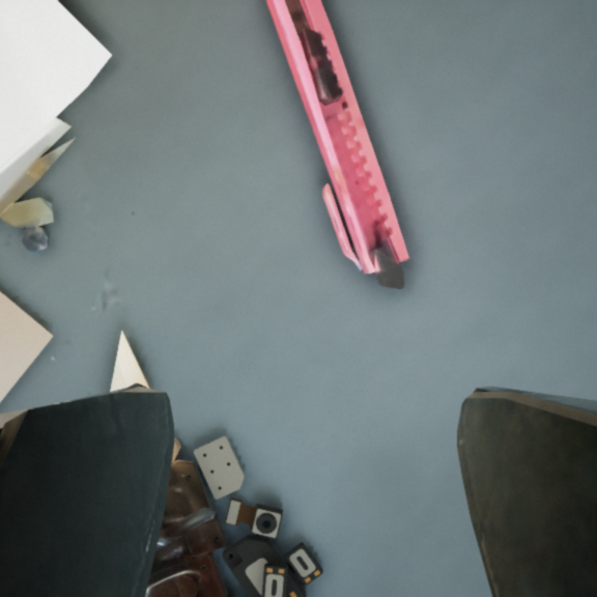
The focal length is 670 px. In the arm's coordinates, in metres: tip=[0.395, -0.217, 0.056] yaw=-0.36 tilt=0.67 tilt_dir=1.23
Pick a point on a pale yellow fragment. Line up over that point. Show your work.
Pale yellow fragment: pixel (35, 208)
Where the gripper would land: (309, 341)
Offset right in the image ~ -0.092 m
Offset up in the image ~ 0.045 m
Image right, in the arm's axes = (cos(yaw), sin(yaw)) = (cos(-0.36), sin(-0.36)) = (0.936, -0.352)
Image up, in the arm's axes = (-sin(yaw), cos(yaw)) = (0.352, 0.936)
Move = offset right * image right + offset up * image up = -0.092 * (0.936, -0.352) + 0.045 * (0.352, 0.936) = (-0.070, 0.075) m
Target = tip + move = (0.395, -0.217) + (-0.070, 0.075) = (0.325, -0.142) m
Distance to move = sqrt((-0.070)**2 + 0.075**2) = 0.103 m
Lined up before moving (within 0.02 m)? 0.103 >= 0.02, so no
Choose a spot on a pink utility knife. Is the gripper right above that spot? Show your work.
Pink utility knife: pixel (352, 157)
Where the gripper would land: (309, 341)
Offset right in the image ~ 0.014 m
Offset up in the image ~ 0.061 m
Image right, in the arm's axes = (cos(yaw), sin(yaw)) = (cos(-0.36), sin(-0.36)) = (0.936, -0.352)
Image up, in the arm's axes = (-sin(yaw), cos(yaw)) = (0.352, 0.936)
Move = offset right * image right + offset up * image up = 0.014 * (0.936, -0.352) + 0.061 * (0.352, 0.936) = (0.035, 0.052) m
Target = tip + move = (0.395, -0.217) + (0.035, 0.052) = (0.430, -0.165) m
Distance to move = sqrt(0.035**2 + 0.052**2) = 0.063 m
Lined up (within 0.02 m)? 0.063 >= 0.02, so no
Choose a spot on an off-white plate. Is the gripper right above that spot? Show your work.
Off-white plate: pixel (230, 478)
Where the gripper would land: (309, 341)
Offset right in the image ~ -0.026 m
Offset up in the image ~ -0.045 m
Image right, in the arm's axes = (cos(yaw), sin(yaw)) = (cos(-0.36), sin(-0.36)) = (0.936, -0.352)
Image up, in the arm's axes = (-sin(yaw), cos(yaw)) = (0.352, 0.936)
Move = offset right * image right + offset up * image up = -0.026 * (0.936, -0.352) + (-0.045) * (0.352, 0.936) = (-0.040, -0.033) m
Target = tip + move = (0.395, -0.217) + (-0.040, -0.033) = (0.355, -0.250) m
Distance to move = sqrt((-0.040)**2 + (-0.033)**2) = 0.052 m
Lined up (within 0.02 m)? 0.052 >= 0.02, so no
